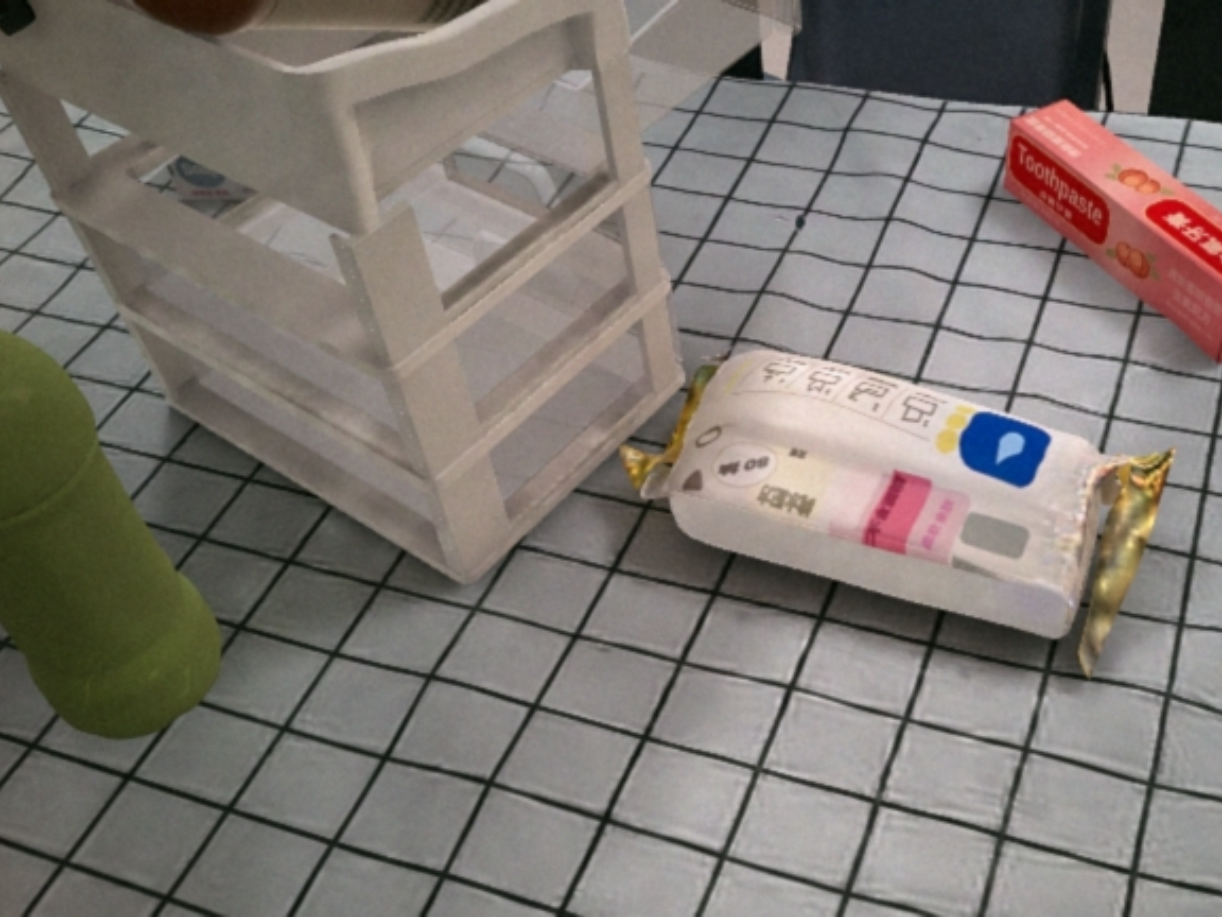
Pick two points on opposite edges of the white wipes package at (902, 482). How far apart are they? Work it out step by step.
True size ≈ 20.5 cm
Edges: (685, 405), (1139, 566)
Apparent size = √((1139 − 685)² + (566 − 405)²) = 482 px
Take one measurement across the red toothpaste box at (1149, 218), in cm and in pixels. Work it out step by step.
True size ≈ 5.7 cm
Edges: (1107, 271), (1179, 182)
Apparent size = √((1179 − 1107)² + (271 − 182)²) = 114 px
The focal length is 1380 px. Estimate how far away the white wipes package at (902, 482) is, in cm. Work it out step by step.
Depth = focal length × true size ÷ apparent size = 1380 × 20.5 ÷ 482 = 58.7 cm
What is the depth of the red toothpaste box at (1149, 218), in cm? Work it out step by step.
Depth = focal length × true size ÷ apparent size = 1380 × 5.7 ÷ 114 = 69.0 cm
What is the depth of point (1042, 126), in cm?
74.3
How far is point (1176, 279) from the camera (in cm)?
67.6
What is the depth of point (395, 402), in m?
0.525
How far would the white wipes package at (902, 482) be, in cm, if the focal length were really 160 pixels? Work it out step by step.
Depth = focal length × true size ÷ apparent size = 160 × 20.5 ÷ 482 = 6.8 cm
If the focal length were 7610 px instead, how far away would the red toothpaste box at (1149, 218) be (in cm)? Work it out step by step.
Depth = focal length × true size ÷ apparent size = 7610 × 5.7 ÷ 114 = 380.5 cm
